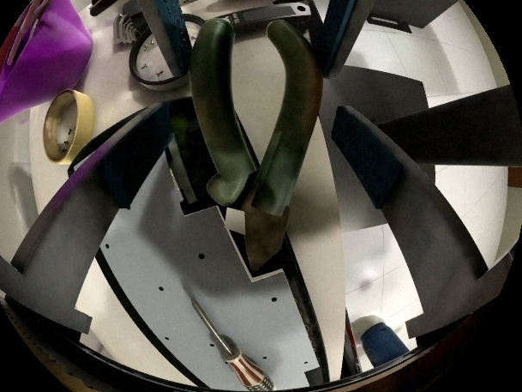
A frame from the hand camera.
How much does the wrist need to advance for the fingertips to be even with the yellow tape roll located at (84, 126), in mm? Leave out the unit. 49
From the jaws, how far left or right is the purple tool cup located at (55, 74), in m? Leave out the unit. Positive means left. 0.19
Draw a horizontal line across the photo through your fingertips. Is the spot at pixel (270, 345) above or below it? below
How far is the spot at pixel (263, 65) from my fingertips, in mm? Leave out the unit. 92
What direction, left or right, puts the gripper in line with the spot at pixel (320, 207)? right
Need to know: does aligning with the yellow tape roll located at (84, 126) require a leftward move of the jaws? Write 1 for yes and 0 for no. 1
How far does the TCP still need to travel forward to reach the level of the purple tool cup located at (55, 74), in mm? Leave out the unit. 46
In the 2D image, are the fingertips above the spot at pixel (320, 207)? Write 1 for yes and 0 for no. 1
